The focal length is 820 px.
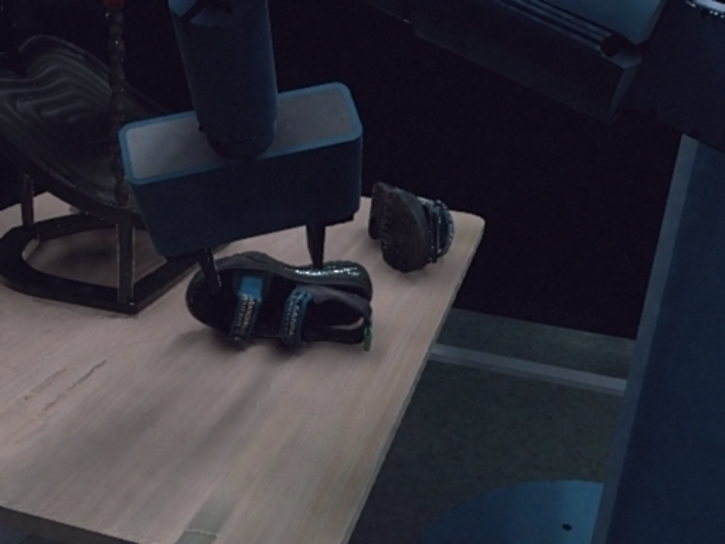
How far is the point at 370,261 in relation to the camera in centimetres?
100.4

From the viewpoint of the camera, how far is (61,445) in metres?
0.605

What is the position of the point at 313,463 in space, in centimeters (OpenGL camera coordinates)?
(-3.6, -14.2, -60.8)

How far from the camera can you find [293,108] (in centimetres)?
50.6

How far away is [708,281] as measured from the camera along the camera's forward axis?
694mm

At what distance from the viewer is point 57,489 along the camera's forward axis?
21.97 inches

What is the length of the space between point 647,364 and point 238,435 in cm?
37.2

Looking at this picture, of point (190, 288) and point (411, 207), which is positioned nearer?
point (190, 288)

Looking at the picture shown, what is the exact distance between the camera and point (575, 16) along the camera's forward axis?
1.009 feet

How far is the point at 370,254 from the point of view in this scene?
1027 millimetres

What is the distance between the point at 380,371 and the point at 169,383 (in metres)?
0.186

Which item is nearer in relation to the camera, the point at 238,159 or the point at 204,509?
the point at 238,159

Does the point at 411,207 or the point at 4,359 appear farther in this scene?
the point at 411,207

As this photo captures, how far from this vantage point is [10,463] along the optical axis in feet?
1.903

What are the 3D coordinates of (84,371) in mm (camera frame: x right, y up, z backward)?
(-238, -85, -706)

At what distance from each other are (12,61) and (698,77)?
78.8 cm

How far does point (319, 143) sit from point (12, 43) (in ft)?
1.821

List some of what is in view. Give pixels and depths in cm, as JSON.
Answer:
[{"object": "shoe rack", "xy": [47, 88], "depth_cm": 90.8}, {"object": "black sandal", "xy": [337, 296], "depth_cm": 76.1}]
